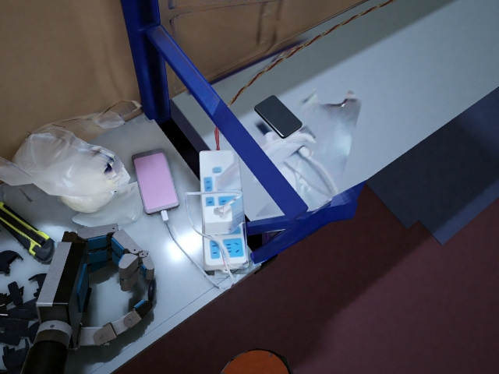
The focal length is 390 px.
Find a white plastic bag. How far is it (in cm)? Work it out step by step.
Location: (61, 157)
Edge pixels: (21, 145), (141, 214)
Size in pixels = √((141 - 21)² + (214 - 145)²) = 138 px
Physical size ≈ 22.7 cm
Distance from the camera = focal length × physical size / size in pixels = 390 × 22.7 / 138 = 64.2 cm
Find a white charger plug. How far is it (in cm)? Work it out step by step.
Location: (214, 227)
Edge pixels: (204, 220), (232, 219)
Size in pixels = √((232 - 204)² + (220 - 219)²) = 28 px
Physical size ≈ 4.6 cm
Distance from the camera = focal length × physical size / size in pixels = 390 × 4.6 / 28 = 64.1 cm
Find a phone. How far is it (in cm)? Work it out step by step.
Location: (151, 191)
Edge pixels: (138, 185), (172, 176)
Size in pixels = √((172 - 138)² + (185 - 176)²) = 35 px
Physical size ≈ 6.6 cm
Distance from the camera = focal length × physical size / size in pixels = 390 × 6.6 / 35 = 73.5 cm
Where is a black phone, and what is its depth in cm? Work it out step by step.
Location: (270, 110)
Edge pixels: (262, 101), (293, 132)
Size in pixels = √((293 - 262)² + (132 - 101)²) = 44 px
Physical size ≈ 9.9 cm
Distance from the camera = focal length × physical size / size in pixels = 390 × 9.9 / 44 = 87.8 cm
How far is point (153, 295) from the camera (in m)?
0.647
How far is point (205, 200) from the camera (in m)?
0.730
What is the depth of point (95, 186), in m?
0.642
